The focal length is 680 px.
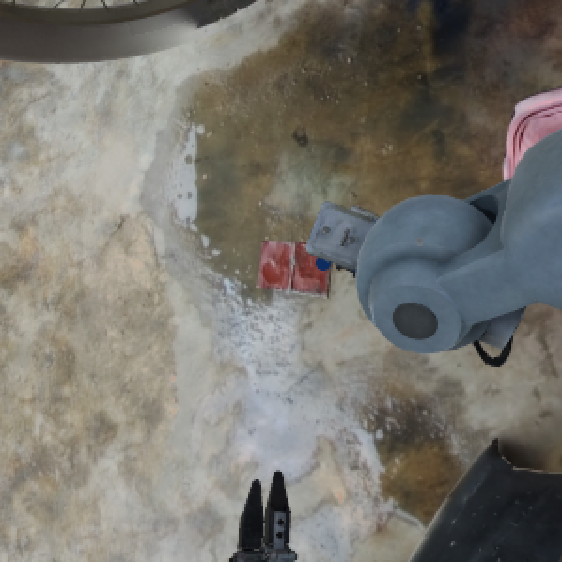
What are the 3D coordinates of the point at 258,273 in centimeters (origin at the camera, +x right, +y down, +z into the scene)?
(-2.6, -1.5, 92.9)

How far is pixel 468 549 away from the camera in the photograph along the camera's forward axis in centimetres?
66.9

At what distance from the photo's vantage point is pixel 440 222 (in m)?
0.385

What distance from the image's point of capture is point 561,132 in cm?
36.4

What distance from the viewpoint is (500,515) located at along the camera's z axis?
26.12 inches

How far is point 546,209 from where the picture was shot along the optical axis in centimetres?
31.9

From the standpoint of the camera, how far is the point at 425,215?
39.1 centimetres

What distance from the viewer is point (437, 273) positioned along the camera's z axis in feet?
1.228

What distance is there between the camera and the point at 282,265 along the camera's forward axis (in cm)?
91.4

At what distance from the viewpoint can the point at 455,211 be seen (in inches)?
15.52
